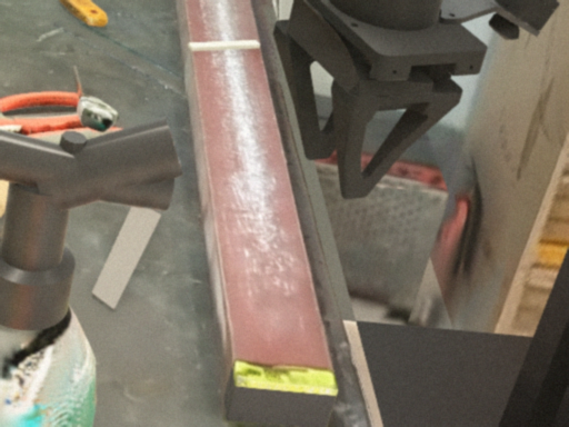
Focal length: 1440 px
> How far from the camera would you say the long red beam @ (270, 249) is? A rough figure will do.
0.81 metres.
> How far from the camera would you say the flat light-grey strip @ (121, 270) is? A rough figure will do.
0.80 metres.
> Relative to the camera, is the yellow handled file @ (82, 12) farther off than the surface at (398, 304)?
Nope.
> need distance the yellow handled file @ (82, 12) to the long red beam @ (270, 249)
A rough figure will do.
0.33 metres.
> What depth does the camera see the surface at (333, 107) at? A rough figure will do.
0.70 metres.
